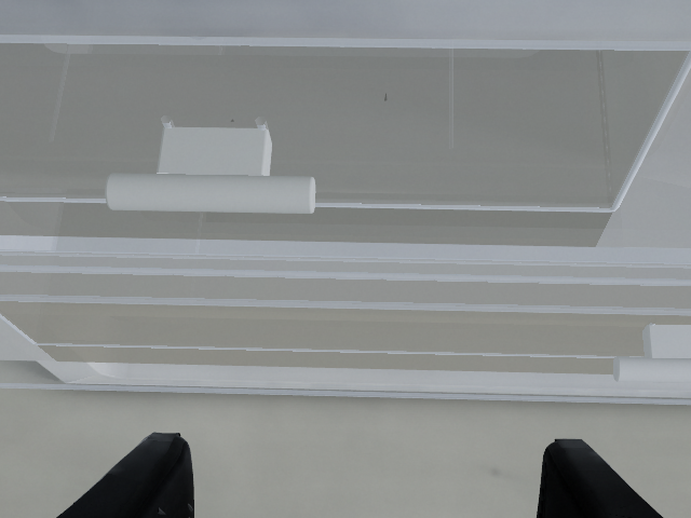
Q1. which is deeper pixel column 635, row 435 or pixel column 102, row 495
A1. pixel column 635, row 435

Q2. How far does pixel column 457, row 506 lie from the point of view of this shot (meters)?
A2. roughly 0.28 m

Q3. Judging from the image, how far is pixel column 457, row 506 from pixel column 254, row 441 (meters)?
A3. roughly 0.07 m

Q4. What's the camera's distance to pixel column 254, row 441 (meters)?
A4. roughly 0.30 m

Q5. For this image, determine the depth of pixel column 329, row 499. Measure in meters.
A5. roughly 0.29 m

